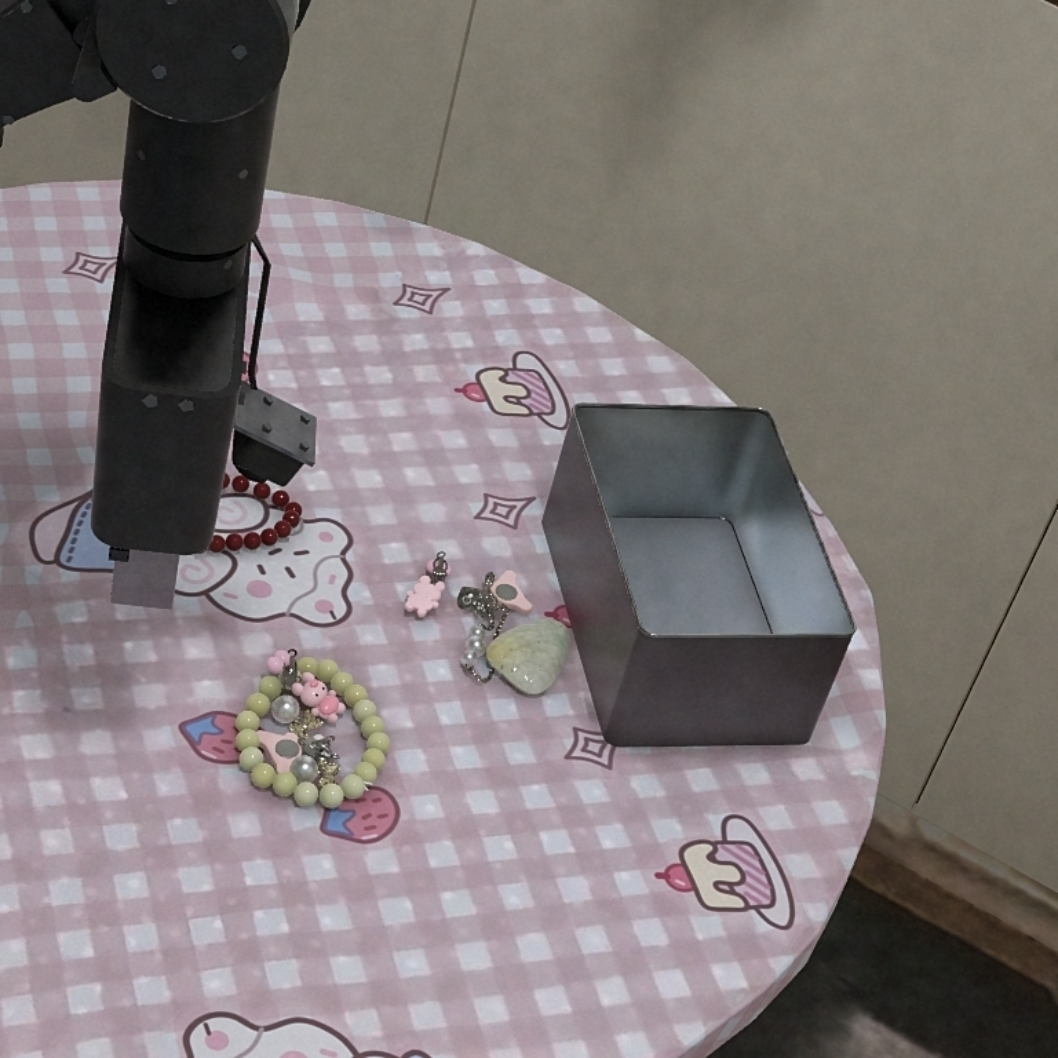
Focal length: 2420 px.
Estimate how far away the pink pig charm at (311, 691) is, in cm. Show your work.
Actual size ≈ 3.8 cm
Endpoints: (274, 653), (337, 718)
Size in the image = √((337 − 274)² + (718 − 653)²) = 91 px
Distance = focal length × actual size / size in the image = 2420 × 3.8 / 91 = 101.1 cm
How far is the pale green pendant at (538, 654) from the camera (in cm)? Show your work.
Actual size ≈ 2.9 cm
Endpoints: (509, 629), (559, 672)
Size in the image = √((559 − 509)² + (672 − 629)²) = 66 px
Distance = focal length × actual size / size in the image = 2420 × 2.9 / 66 = 106.3 cm
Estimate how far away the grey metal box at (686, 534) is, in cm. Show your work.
Actual size ≈ 16.5 cm
Endpoints: (649, 403), (747, 745)
Size in the image = √((747 − 649)² + (745 − 403)²) = 356 px
Distance = focal length × actual size / size in the image = 2420 × 16.5 / 356 = 112.2 cm
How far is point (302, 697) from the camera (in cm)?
99.9
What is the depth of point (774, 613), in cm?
109.5
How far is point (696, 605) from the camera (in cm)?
110.1
